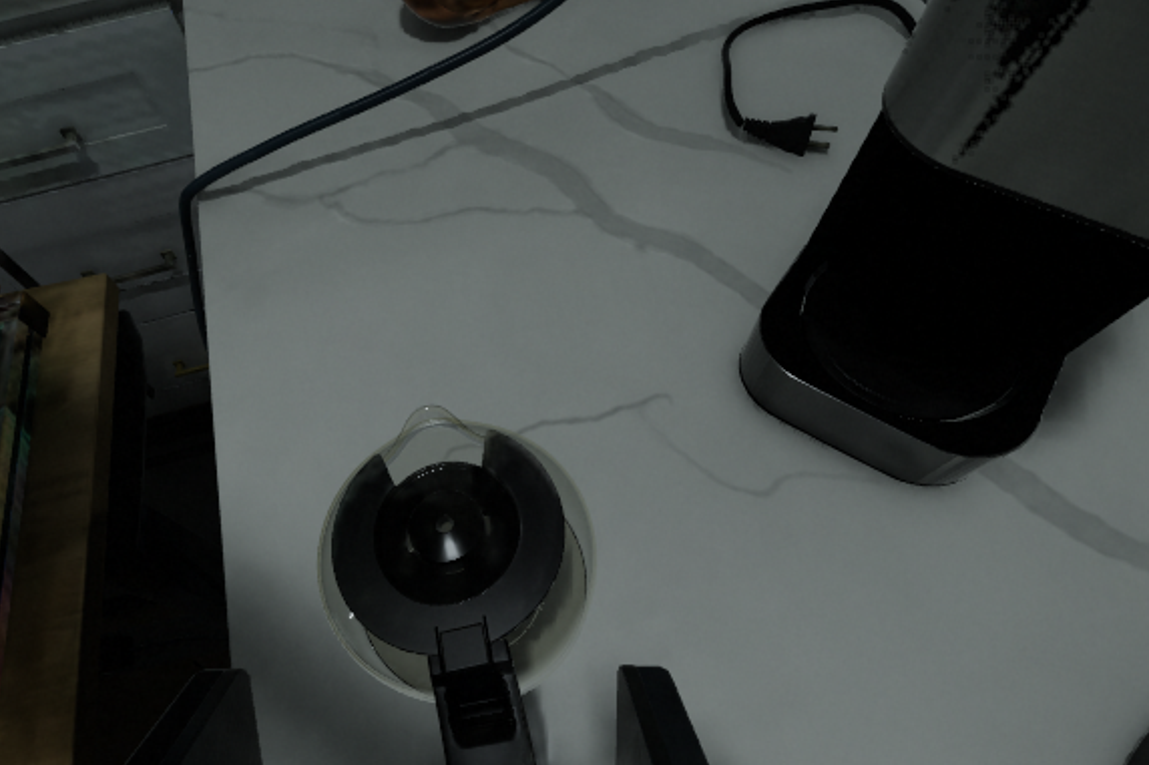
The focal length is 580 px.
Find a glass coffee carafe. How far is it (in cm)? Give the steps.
Pixel: (442, 513)
Endpoints: (321, 597), (570, 651)
Size in pixels = sqrt((570 - 321)**2 + (651 - 597)**2) = 255 px
Actual size ~ 10.4 cm
Distance = focal length * actual size / size in pixels = 580 * 10.4 / 255 = 23.7 cm
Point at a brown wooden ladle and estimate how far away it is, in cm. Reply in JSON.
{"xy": [446, 1], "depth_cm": 52.9}
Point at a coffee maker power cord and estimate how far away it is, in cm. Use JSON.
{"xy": [786, 133], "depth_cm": 42.5}
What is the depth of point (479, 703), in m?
0.210
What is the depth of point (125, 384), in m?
0.698
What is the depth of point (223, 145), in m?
0.485
